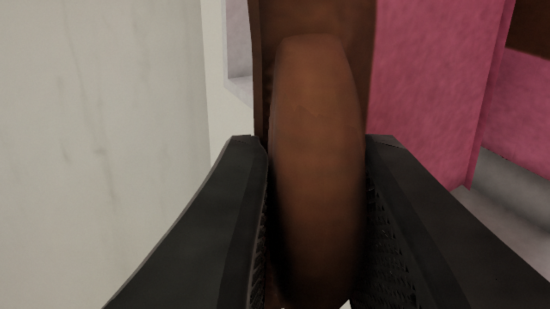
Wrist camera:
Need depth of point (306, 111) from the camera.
~61 millimeters
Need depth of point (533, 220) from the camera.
~162 millimeters
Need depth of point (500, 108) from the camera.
~154 millimeters
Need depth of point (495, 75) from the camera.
~119 millimeters
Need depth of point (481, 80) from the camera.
~118 millimeters
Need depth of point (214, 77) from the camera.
~439 millimeters
